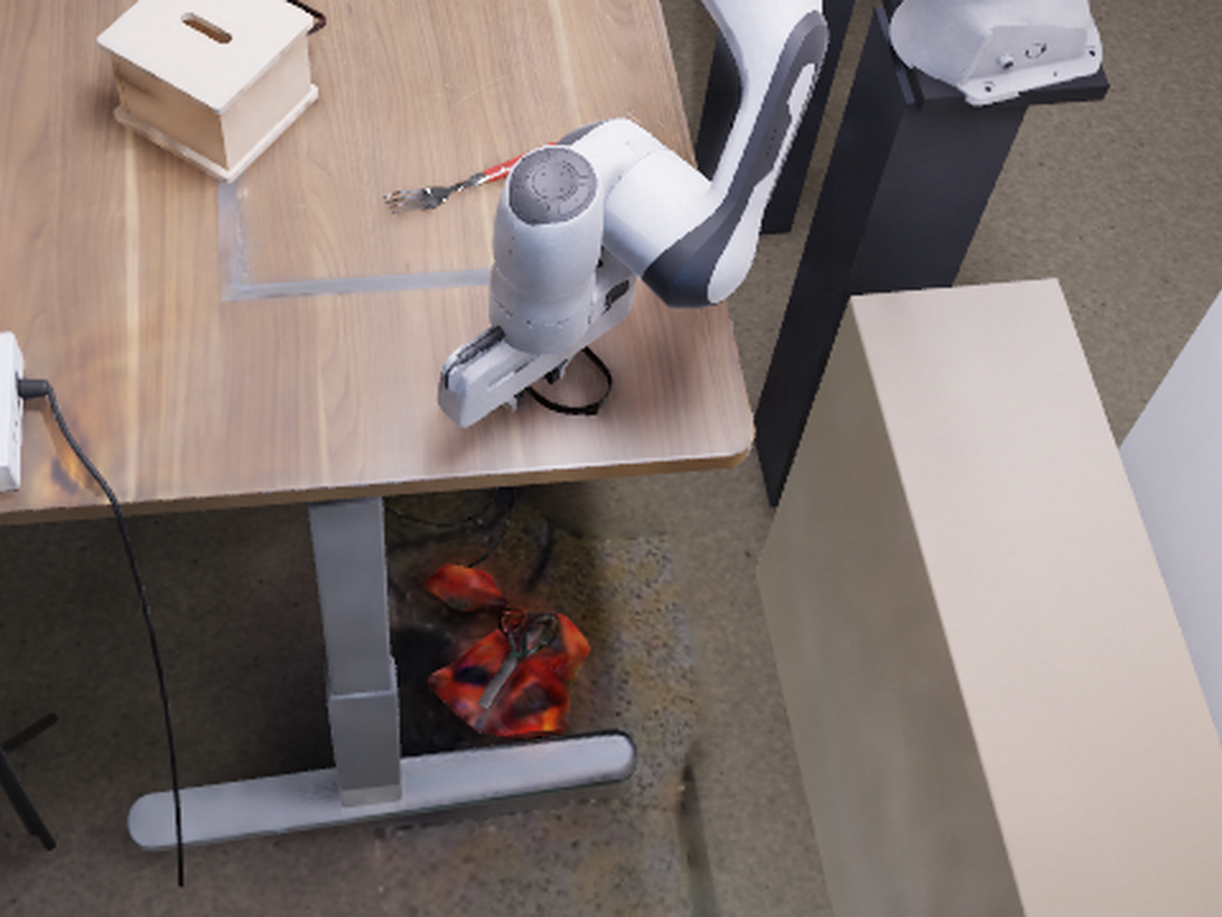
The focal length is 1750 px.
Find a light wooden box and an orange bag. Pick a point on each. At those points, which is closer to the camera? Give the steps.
Light wooden box: pixel (238, 90), depth ~ 163.8 cm
Orange bag: pixel (472, 673), depth ~ 236.9 cm
Depths: 163.8 < 236.9
Closer to the camera: light wooden box
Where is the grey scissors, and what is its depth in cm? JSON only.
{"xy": [512, 661], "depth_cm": 237.0}
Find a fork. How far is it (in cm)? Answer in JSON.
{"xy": [502, 169], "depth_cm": 174.0}
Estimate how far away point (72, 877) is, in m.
2.236
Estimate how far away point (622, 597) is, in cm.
248.9
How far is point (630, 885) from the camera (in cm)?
227.5
